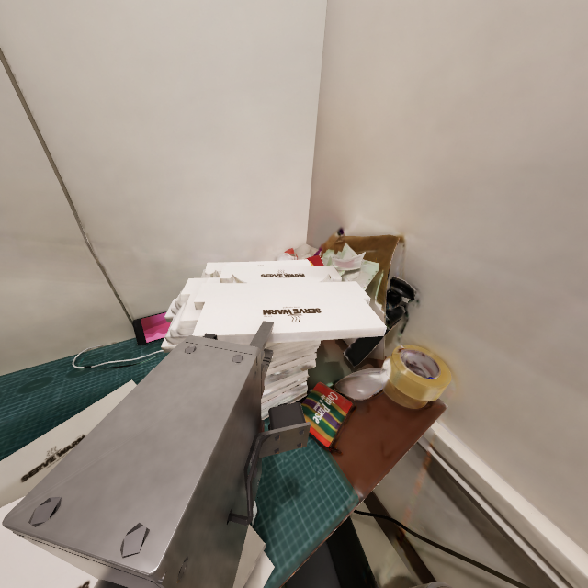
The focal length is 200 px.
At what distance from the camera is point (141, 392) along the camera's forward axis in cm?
8.0

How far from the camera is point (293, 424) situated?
0.433 ft

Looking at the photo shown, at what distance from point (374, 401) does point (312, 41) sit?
0.903 metres

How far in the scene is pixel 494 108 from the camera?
0.308 metres

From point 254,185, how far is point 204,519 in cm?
66.3

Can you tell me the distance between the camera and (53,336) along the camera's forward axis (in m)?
0.502

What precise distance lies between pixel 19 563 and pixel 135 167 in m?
0.630

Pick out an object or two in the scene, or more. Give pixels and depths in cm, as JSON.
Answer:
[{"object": "dark cord", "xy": [509, 581], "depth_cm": 38.6}, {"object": "striped colourful pouch", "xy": [323, 402], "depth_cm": 44.2}, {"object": "yellow tape roll", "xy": [440, 372], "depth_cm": 43.1}]

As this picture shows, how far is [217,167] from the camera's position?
0.522 m

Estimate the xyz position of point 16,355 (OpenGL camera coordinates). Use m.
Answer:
(-0.664, -0.146, -0.479)

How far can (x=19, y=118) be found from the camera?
0.340 meters

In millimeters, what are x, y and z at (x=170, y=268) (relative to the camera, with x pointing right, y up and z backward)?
(-353, 72, -573)

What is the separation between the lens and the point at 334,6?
0.477 meters

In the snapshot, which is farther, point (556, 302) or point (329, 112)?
point (329, 112)

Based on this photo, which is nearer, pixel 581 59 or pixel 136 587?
pixel 136 587

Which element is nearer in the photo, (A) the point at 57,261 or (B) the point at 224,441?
(B) the point at 224,441

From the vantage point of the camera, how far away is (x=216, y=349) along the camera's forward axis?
0.104 meters

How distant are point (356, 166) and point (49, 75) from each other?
0.608m
